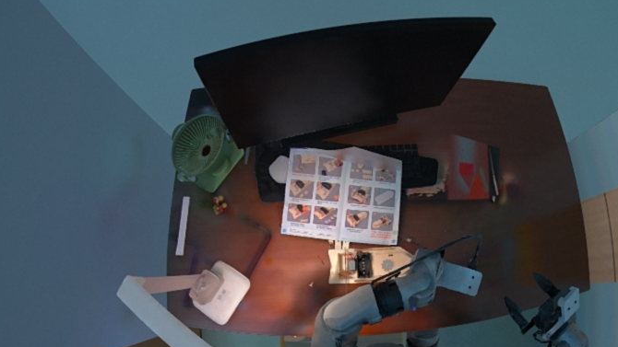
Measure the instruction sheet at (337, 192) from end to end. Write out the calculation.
Actual size ≈ 28.2 cm
Edges: (286, 188), (400, 198)
Apparent size = √((400 - 286)² + (198 - 188)²) = 114 px
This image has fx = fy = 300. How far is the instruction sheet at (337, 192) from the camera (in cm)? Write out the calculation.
Depth = focal length · actual size / apparent size = 300 · 28.2 / 114 = 74.2 cm
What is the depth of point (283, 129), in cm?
64.2
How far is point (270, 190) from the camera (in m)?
0.743
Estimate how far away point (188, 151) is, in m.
0.656
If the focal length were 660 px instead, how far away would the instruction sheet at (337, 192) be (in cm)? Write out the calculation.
Depth = focal length · actual size / apparent size = 660 · 28.2 / 114 = 163.3 cm
